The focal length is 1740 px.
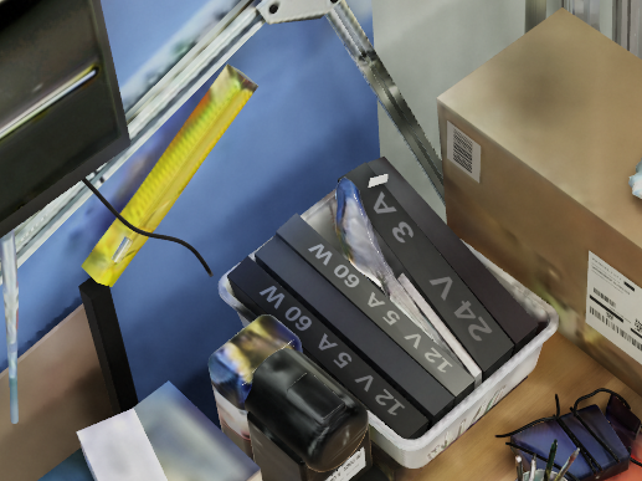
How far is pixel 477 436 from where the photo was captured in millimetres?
2210

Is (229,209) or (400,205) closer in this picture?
(400,205)

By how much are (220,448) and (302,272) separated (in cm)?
26.5

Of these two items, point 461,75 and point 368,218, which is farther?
point 461,75

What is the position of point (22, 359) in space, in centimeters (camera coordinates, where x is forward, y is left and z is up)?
(222.8, 38.2, -15.3)

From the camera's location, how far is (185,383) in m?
2.630

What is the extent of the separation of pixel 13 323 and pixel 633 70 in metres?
0.820

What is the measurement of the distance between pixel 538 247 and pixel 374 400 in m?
0.303

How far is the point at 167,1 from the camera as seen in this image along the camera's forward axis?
2.103m

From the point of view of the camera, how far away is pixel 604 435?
2.154 m

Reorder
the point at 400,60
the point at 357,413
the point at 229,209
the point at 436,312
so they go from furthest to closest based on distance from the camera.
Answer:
1. the point at 400,60
2. the point at 229,209
3. the point at 436,312
4. the point at 357,413

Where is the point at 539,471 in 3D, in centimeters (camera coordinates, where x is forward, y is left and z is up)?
(207.7, -26.1, -27.6)

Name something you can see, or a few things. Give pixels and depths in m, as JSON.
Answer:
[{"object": "white plastic bin", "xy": [415, 448], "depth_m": 2.038}, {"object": "black carton", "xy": [523, 321], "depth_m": 2.141}]

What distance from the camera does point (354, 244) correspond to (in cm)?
216.6

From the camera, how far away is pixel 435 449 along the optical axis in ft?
6.929

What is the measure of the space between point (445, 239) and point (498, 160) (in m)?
0.134

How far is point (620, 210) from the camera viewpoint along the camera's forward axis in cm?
202.5

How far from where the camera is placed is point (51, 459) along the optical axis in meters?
2.403
